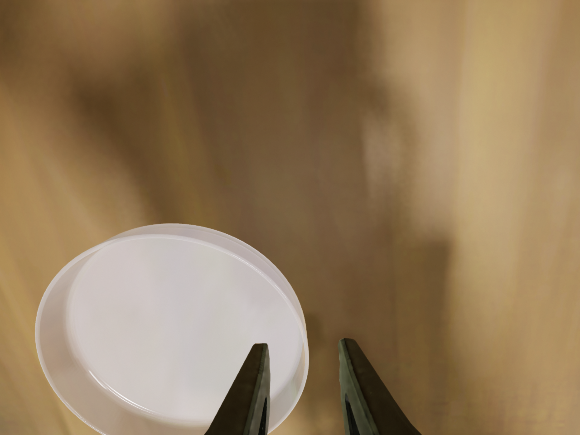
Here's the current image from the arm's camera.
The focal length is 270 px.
### Depth comparison between the surface at [266, 369] and the surface at [218, 421]: which is farther?
surface at [266, 369]

### Is the surface at [247, 382] at less than 2 inches from the camera?
No

### Between the surface at [385, 403] and the surface at [254, 350], how much farther out is the latter, in inches? Number only.
0.9

### how far the surface at [385, 403] from the surface at [254, 350]
Report lengths in inches. Number only.
1.6

### What distance is the surface at [362, 388] from the camera at, in inches? Number only.
2.7

### please estimate depth for the surface at [258, 388]
Report lengths in inches. Number only.
2.7

### Checking: how far is the surface at [362, 388] from the surface at [218, 421], in inches? Number only.
1.4

### distance the surface at [247, 382] and the surface at [266, 369]
Report lengths in inches. Number only.
0.5

